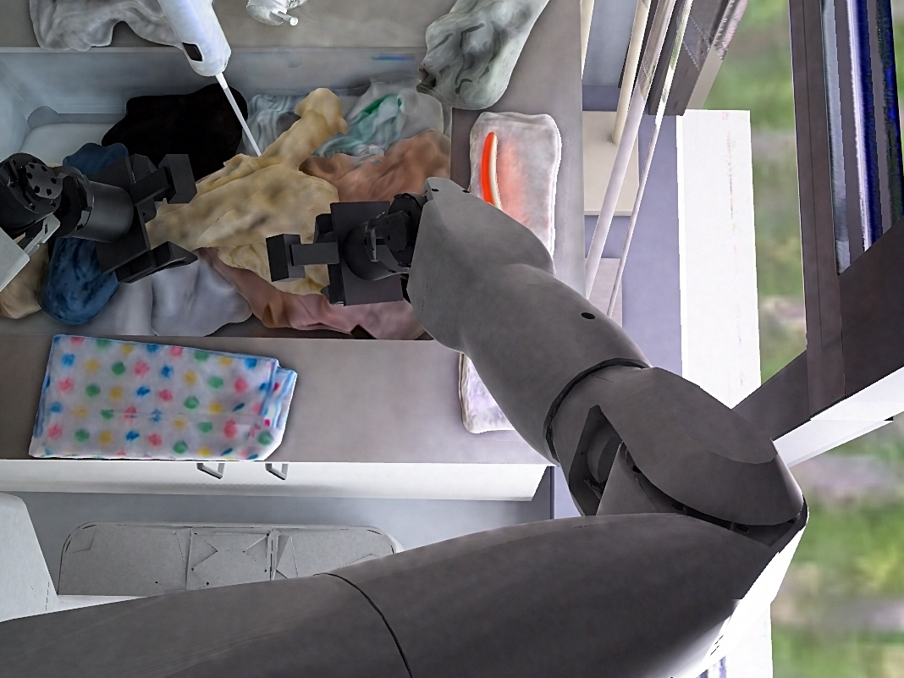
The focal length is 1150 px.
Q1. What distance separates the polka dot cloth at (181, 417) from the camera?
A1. 1.13m.

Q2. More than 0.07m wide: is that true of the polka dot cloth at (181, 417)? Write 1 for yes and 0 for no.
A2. 1

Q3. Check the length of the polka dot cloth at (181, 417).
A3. 0.24m.

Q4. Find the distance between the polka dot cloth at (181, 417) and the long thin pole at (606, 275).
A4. 0.93m.

